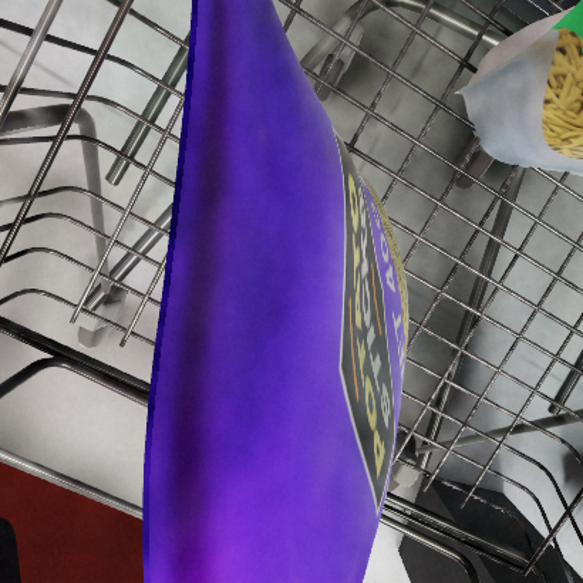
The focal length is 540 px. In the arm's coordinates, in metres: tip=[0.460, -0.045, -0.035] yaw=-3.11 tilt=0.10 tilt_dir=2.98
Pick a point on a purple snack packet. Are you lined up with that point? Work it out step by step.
Purple snack packet: at (280, 465)
Going straight down, the gripper lands at: (318, 490)
Error right in the picture ≈ -0.008 m
Error up in the picture ≈ 0.009 m
Picture right, in the arm's axes = (cos(yaw), sin(yaw)) = (cos(-3.11), sin(-3.11)) = (-1.000, -0.032)
Picture up, in the arm's axes = (-sin(yaw), cos(yaw)) = (0.032, -1.000)
Move = error right × picture right + error up × picture up = -0.008 × (-1.000, -0.032) + 0.009 × (0.032, -1.000) = (0.008, -0.009) m
New position = tip + move = (0.460, -0.045) + (0.008, -0.009) = (0.468, -0.054) m
Length of the move = √(0.008² + (-0.009)²) = 0.012 m
Lined up (within 0.02 m)? 0.012 < 0.02, so yes
